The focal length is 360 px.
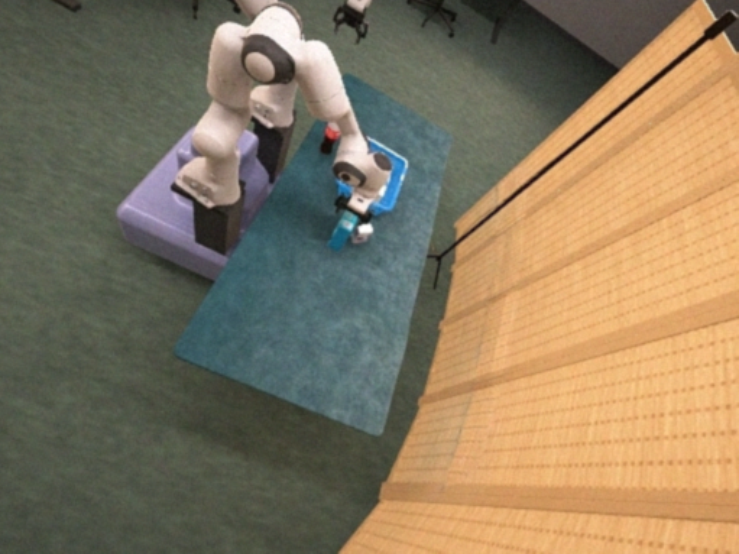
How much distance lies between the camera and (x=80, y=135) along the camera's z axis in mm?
2005

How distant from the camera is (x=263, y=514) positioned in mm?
1618

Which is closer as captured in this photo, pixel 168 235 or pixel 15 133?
pixel 168 235

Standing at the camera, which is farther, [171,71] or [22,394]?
[171,71]

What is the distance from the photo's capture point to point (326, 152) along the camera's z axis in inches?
64.66

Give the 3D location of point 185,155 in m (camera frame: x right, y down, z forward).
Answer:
(-0.740, -0.490, 1.452)

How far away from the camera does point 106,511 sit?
1428 millimetres

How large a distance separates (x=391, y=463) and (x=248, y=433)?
76.4cm

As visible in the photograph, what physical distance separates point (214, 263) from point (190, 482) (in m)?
0.96

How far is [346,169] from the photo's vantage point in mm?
1103

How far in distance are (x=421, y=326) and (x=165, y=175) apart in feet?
5.45

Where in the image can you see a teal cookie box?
[343, 230]

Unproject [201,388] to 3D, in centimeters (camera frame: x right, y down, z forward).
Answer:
(-80.3, 53.4, 172.7)

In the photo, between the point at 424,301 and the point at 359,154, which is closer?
the point at 359,154

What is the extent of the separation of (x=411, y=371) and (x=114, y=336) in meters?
1.56

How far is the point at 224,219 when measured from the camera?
138.9 cm

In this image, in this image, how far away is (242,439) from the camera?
5.595 feet

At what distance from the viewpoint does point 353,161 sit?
1.10 metres
